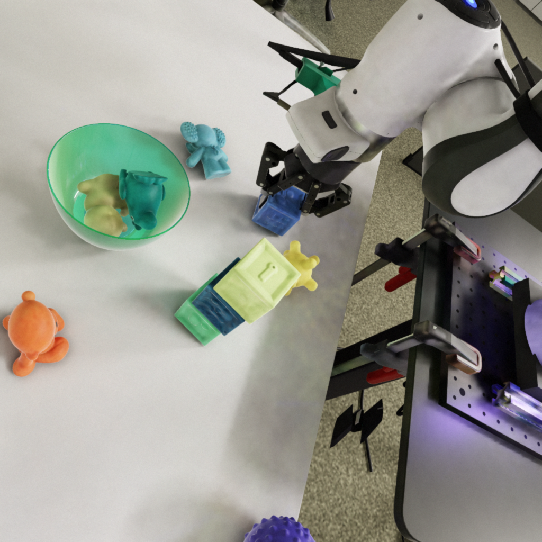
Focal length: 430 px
Between the light blue toy at pixel x=201, y=139 and the spot at x=343, y=165, the one more in the foreground is the spot at x=343, y=165.
The camera sees the dark blue cube at pixel x=207, y=298 at a depth of 45.6 cm.
The estimated depth of the orange toy at pixel x=34, y=335 from the camera is 37.1 cm.
Between the spot at x=60, y=488 and the dark green toy at pixel x=140, y=194, the one that lies farther from the camera is the dark green toy at pixel x=140, y=194.
As far as I can tell, the green cube at pixel x=209, y=333 is 49.7 cm from the camera.
